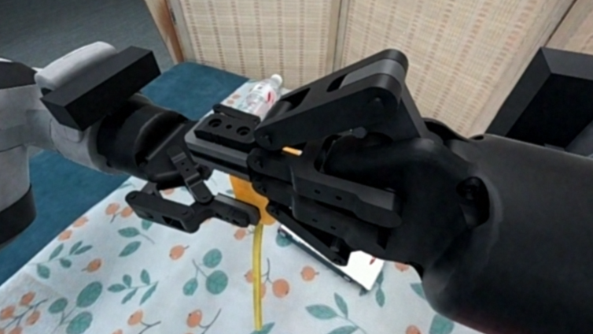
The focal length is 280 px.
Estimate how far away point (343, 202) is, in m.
0.110
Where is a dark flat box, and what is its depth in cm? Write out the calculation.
Location: (281, 231)
Opposite edges: (278, 227), (350, 282)
Size in pixels = sqrt((350 - 278)^2 + (282 - 227)^2) = 91 px
Real size ≈ 14.5 cm
Distance from the camera = focal length * real size / size in pixels = 280 * 14.5 / 91 = 44.6 cm
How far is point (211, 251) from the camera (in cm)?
46.9
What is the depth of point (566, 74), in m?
0.113
